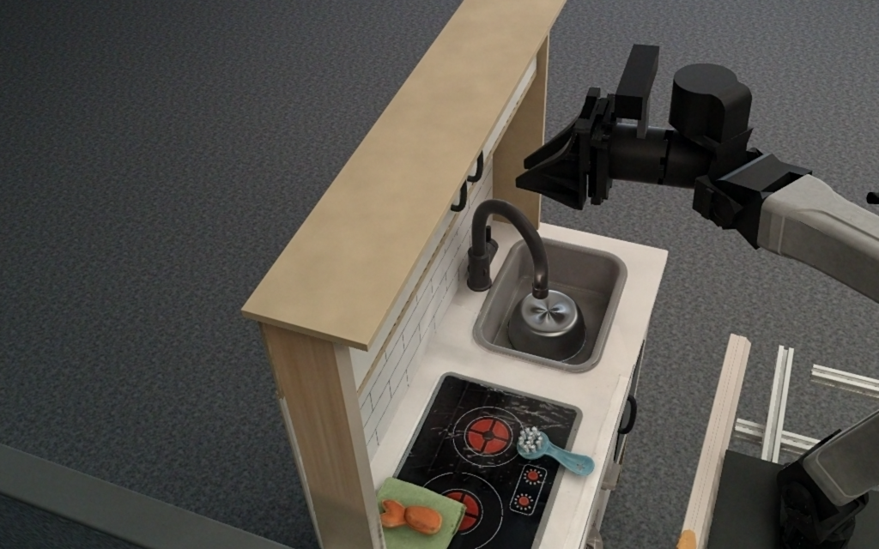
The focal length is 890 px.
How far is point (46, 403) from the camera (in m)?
2.011
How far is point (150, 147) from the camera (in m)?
2.673
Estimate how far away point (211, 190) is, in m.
2.516
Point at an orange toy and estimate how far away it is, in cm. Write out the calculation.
Pixel: (423, 522)
Edges: (385, 512), (441, 523)
Apparent size = sqrt((441 - 385)**2 + (523 - 512)**2) = 57 px
True size ~ 6.8 cm
Depth = focal length * true size / apparent size = 890 * 6.8 / 57 = 106.2 cm
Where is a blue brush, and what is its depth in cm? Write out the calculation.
Pixel: (531, 443)
Edges: (520, 436), (587, 475)
Apparent size = sqrt((587 - 520)**2 + (475 - 436)**2) = 78 px
True size ~ 9.3 cm
Depth = focal length * true size / apparent size = 890 * 9.3 / 78 = 106.1 cm
